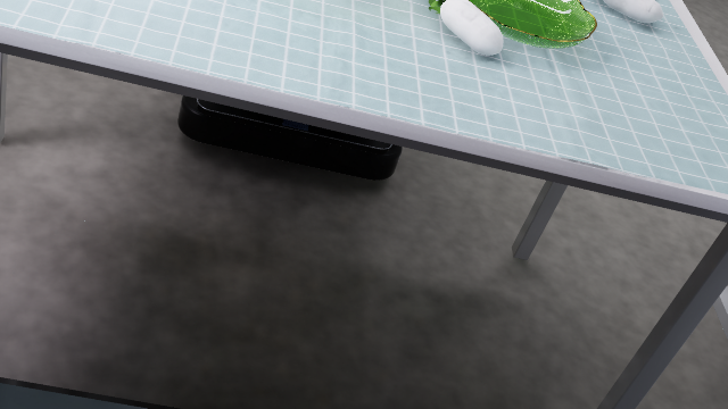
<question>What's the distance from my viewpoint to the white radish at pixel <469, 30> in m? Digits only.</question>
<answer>1.38</answer>
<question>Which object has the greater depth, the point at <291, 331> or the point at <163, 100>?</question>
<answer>point at <163, 100></answer>
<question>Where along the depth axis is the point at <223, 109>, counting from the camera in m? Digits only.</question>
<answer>2.19</answer>
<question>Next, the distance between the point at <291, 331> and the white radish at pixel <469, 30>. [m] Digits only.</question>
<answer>0.79</answer>
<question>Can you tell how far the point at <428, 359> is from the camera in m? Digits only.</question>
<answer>1.92</answer>
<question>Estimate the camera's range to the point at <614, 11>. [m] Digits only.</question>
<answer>1.68</answer>
